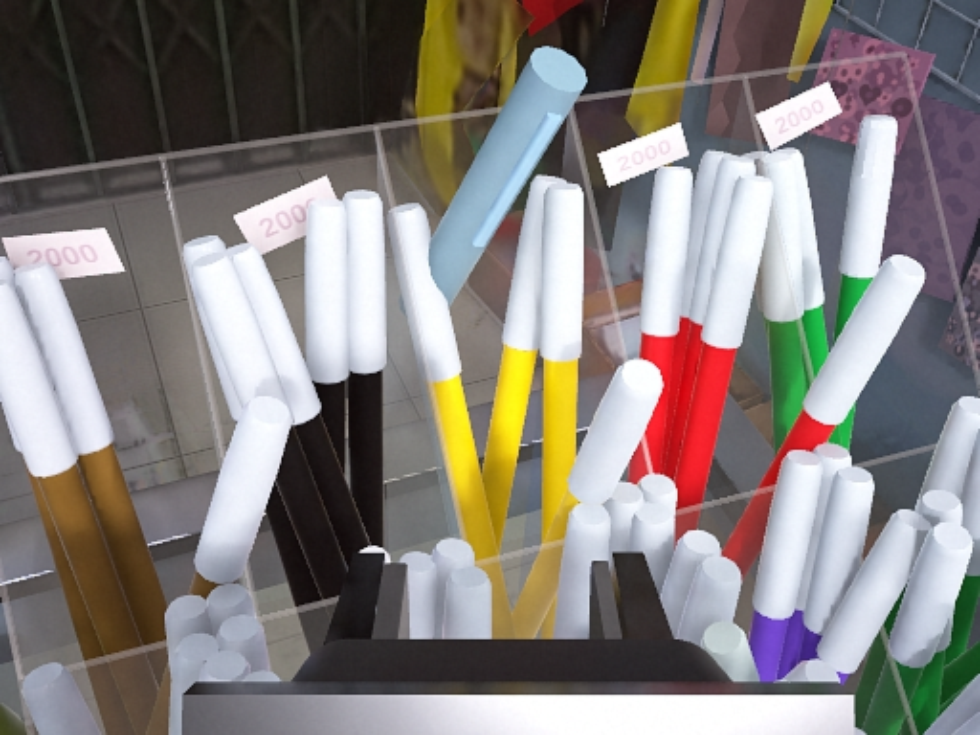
<question>Distance from camera: which is greater, the yellow marker seen at x=502, y=441 or the marker seen at x=890, y=544?</question>
<answer>yellow marker</answer>
<question>Please give distance of the red marker seen at x=824, y=408 from the yellow marker seen at x=502, y=441. Give it in metres. Just the number.</question>
<answer>0.076</answer>
<question>If you stretched a string from the marker seen at x=890, y=544 straight to the light blue pen seen at x=504, y=171, how long would it be in metres? Just the number.</question>
<answer>0.111</answer>
<question>need width of the light blue pen
Give it in metres. Just the number.</question>
<answer>0.011</answer>
